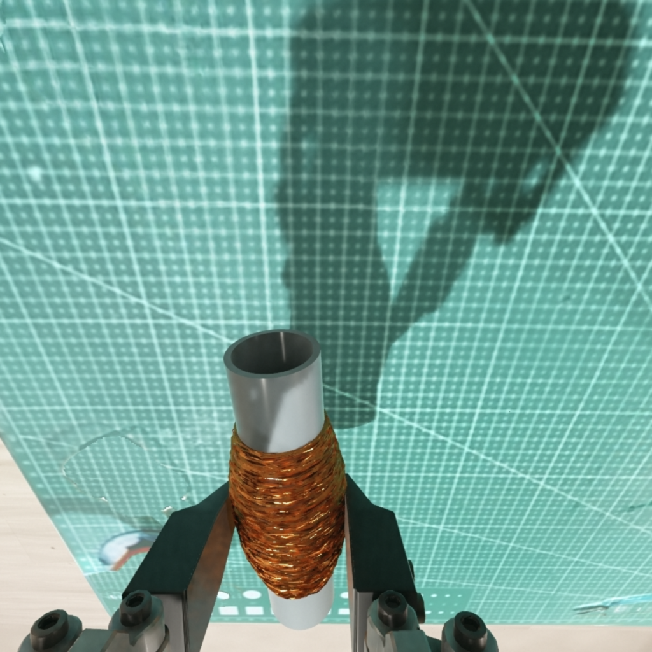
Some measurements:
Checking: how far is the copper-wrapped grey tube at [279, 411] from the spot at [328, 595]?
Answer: 8.8 centimetres
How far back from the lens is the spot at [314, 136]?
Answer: 12.3 centimetres
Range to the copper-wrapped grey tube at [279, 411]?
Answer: 9.1 centimetres
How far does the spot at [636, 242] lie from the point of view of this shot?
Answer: 14.2 centimetres
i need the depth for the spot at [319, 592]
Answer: 12.9 centimetres
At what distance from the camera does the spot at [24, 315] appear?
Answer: 15.5 centimetres
